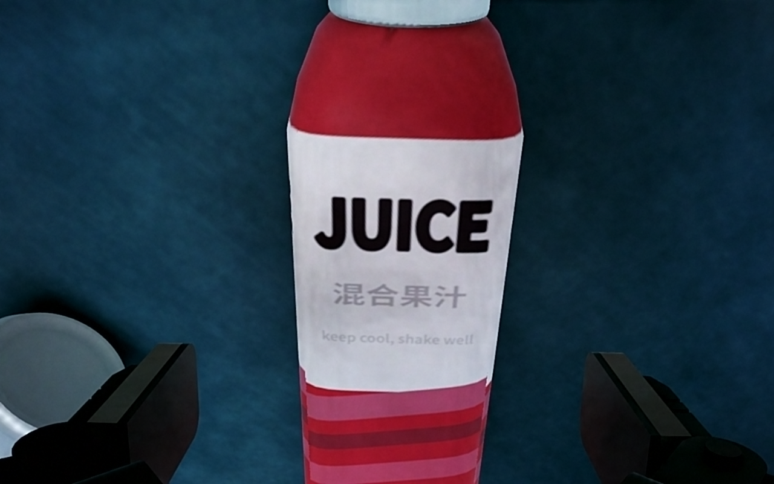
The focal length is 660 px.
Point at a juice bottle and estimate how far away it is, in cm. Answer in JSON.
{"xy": [384, 299], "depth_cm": 17.0}
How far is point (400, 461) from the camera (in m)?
0.198
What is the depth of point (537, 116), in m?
0.205
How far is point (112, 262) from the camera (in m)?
0.233
